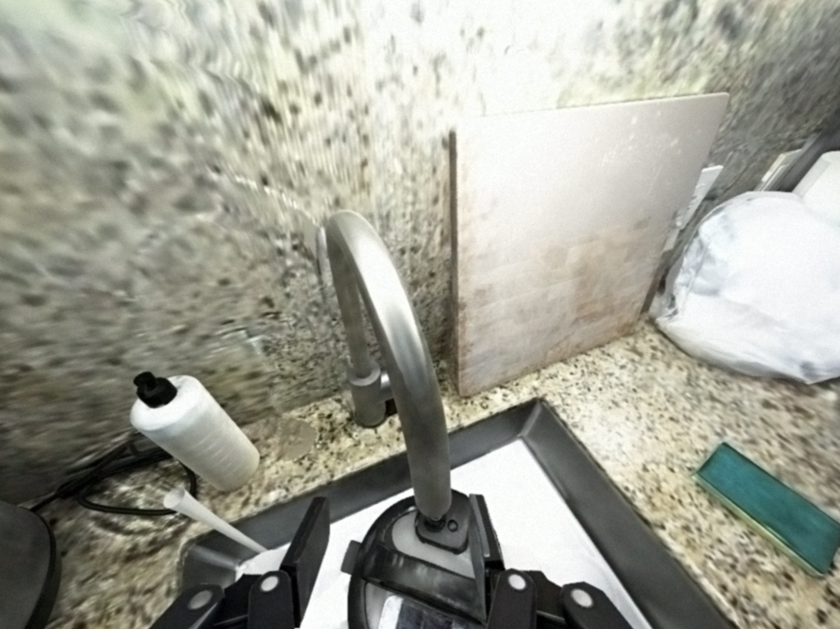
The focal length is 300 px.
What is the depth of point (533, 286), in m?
0.411
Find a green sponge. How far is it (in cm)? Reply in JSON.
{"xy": [787, 522], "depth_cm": 33.5}
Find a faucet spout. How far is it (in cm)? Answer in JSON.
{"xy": [427, 418], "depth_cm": 13.3}
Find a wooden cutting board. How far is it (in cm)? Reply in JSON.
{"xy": [562, 280], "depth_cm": 42.9}
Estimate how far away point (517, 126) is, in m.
0.299
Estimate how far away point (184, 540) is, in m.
0.345
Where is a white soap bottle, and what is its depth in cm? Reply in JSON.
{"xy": [231, 457], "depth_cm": 34.8}
